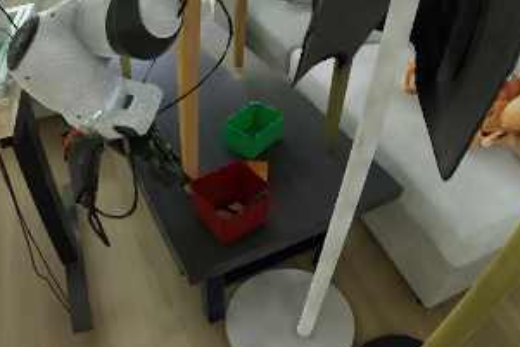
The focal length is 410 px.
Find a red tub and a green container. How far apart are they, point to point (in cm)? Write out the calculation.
Red tub: at (213, 183), depth ≈ 86.4 cm
Green container: at (258, 125), depth ≈ 114.1 cm
Difference in the image plane ≈ 18.8 cm
Depth difference = 114.1 − 86.4 = 27.7 cm
Total distance = √(difference in the image plane² + depth difference²) = √(18.8² + 27.7²) = 33.5 cm
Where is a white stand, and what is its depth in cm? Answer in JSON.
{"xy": [304, 315], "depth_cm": 105.1}
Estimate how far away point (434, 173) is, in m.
1.065
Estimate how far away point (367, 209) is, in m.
0.986
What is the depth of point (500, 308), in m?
1.257
